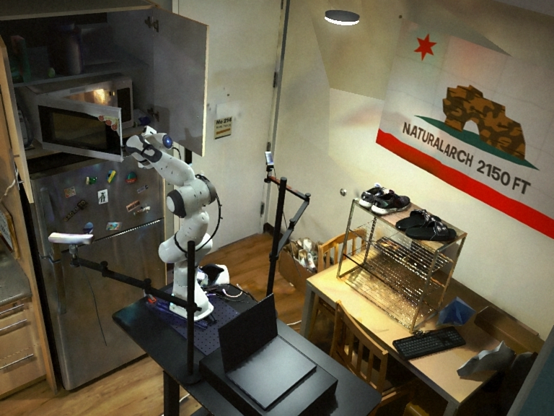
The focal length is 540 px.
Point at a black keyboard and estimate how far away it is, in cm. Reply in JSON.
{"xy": [409, 350], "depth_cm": 312.2}
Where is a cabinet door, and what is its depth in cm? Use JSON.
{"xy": [173, 40], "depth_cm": 272.8}
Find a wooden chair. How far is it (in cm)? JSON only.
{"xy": [332, 242], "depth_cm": 377.7}
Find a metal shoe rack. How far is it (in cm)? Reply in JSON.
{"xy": [437, 245], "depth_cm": 296.1}
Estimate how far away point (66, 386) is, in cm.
353.1
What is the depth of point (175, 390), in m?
3.103
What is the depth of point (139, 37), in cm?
295.1
